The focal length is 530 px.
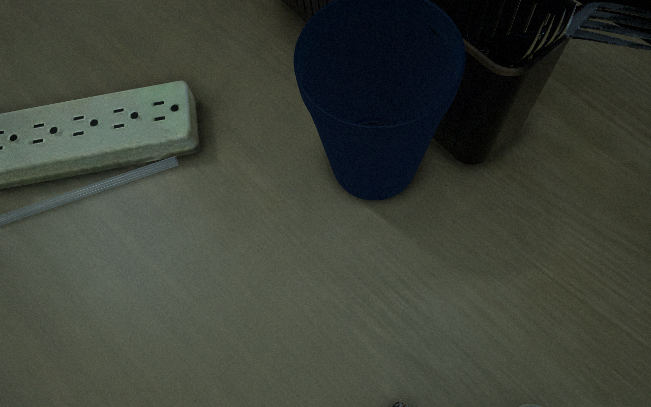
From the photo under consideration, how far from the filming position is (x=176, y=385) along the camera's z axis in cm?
32.8

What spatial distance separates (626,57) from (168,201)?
1.149ft

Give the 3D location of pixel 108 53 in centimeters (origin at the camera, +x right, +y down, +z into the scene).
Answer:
(-17.6, -12.1, 43.1)

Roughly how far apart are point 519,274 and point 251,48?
0.262 m

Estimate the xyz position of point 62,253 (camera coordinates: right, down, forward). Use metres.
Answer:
(-0.181, 0.034, 0.367)

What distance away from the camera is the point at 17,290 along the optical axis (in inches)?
14.15

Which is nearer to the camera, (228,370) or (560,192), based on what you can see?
(228,370)

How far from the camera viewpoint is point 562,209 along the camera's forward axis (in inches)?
13.88

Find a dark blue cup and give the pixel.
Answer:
[343,76]

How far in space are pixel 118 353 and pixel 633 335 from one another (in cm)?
31.7

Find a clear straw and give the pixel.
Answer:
(157, 166)

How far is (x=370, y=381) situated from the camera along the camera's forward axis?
1.051 ft

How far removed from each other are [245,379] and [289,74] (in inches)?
8.84

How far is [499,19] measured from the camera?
1.078 feet

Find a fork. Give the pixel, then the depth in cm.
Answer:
(576, 22), 26.1 cm

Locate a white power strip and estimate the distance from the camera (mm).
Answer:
[58, 130], 373 mm

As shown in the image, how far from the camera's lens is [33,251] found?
370 mm

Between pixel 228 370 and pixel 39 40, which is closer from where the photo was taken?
pixel 228 370

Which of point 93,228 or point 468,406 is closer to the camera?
point 468,406

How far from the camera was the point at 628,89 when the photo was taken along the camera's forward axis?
0.383m

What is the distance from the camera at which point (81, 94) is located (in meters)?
0.418
